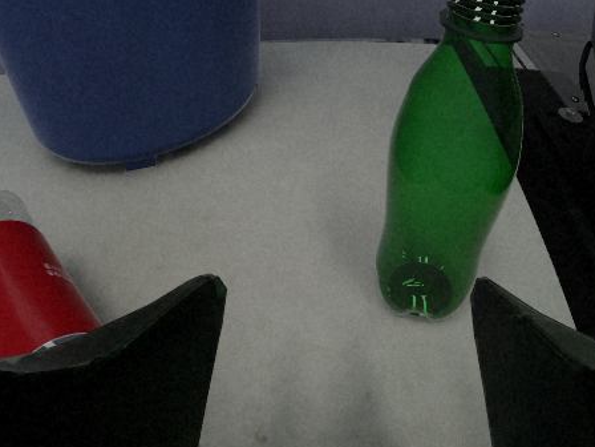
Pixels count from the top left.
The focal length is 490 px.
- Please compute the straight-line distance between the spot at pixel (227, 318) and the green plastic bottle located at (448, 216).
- ~134 millimeters
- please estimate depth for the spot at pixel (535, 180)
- It's 346 millimeters away.
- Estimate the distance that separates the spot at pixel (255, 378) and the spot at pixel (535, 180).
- About 259 millimeters, straight-line.
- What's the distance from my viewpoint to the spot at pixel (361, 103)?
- Around 400 millimeters.
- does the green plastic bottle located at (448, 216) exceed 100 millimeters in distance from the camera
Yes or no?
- yes
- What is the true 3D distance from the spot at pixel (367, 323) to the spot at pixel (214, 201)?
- Looks like 135 millimeters.
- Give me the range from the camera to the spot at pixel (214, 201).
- Around 324 millimeters.
